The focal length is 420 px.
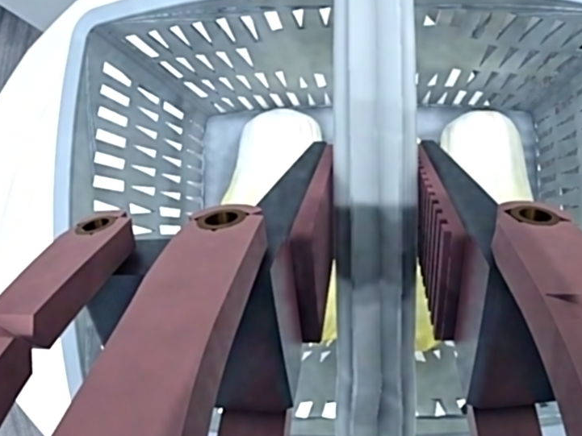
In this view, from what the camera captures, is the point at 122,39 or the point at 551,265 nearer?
the point at 551,265

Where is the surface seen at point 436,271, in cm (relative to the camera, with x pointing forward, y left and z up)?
(6.0, -2.2, -0.8)

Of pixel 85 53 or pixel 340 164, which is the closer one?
pixel 340 164

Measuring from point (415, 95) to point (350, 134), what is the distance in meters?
0.017

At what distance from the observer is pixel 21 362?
0.030m

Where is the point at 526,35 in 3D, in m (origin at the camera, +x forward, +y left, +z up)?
(0.230, -0.150, 0.128)

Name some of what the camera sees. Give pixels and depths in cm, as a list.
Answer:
- grey basket (392,6): 8.0 cm

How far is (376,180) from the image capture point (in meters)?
0.080

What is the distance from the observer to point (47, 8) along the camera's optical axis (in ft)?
1.952

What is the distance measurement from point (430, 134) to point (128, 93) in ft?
0.880

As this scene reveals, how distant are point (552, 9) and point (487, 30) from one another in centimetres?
4.7

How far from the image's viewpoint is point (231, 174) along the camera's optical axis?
1.354ft

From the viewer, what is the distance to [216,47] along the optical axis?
0.924 ft

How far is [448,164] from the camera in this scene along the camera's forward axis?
0.080 meters

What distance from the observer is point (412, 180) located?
8.0 cm

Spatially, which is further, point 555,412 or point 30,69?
point 30,69

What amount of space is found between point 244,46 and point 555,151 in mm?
273

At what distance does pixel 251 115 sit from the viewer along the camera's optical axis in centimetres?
41.2
